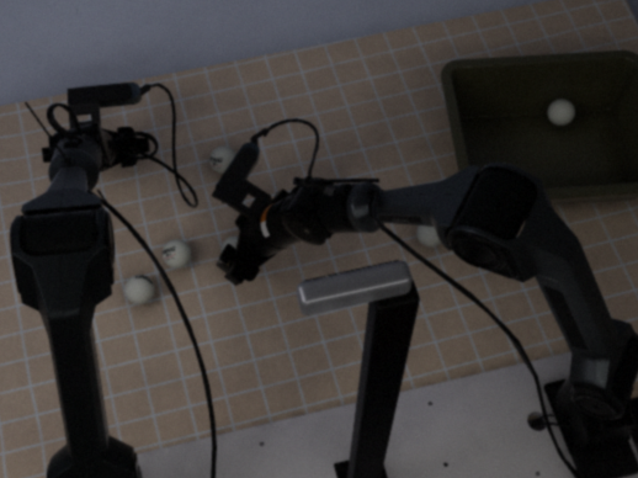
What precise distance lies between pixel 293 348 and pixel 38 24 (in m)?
0.571

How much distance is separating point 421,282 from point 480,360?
13.4 centimetres

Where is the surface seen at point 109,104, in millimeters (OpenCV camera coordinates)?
(-281, -181, 1368)

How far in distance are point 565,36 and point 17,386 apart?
38.86 inches

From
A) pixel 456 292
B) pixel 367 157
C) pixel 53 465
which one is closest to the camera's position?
pixel 53 465

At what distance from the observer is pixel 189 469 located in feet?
4.159

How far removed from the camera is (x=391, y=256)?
1.433 meters

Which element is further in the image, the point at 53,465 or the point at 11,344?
the point at 11,344

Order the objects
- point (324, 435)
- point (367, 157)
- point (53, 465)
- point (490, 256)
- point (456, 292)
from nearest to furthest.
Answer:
1. point (490, 256)
2. point (53, 465)
3. point (324, 435)
4. point (456, 292)
5. point (367, 157)

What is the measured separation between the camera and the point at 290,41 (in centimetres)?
159.0

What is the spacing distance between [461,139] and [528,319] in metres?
0.262

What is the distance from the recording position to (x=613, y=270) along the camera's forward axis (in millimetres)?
1433

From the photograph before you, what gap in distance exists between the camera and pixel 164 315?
137.9cm

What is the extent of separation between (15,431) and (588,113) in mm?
941

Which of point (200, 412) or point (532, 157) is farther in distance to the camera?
point (532, 157)

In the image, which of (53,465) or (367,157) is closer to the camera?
(53,465)

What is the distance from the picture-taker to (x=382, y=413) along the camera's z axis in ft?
3.369

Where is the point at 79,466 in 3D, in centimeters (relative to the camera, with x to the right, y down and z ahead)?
(-24.9, 23.6, 106.7)

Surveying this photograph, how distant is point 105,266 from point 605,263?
744mm

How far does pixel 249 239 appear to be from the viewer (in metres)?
1.307

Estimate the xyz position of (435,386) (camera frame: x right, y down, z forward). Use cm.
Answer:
(15.0, 18.9, 132.7)

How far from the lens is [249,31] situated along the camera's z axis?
5.070 feet

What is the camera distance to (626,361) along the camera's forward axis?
117.4 centimetres
